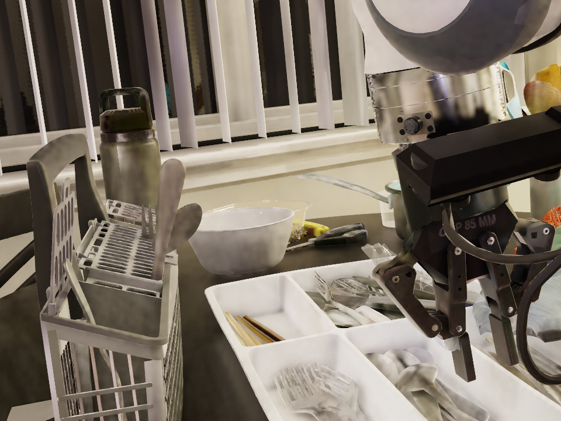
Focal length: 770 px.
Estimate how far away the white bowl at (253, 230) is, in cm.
109.3
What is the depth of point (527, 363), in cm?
35.5
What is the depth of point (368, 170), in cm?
169.5
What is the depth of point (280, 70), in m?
1.692
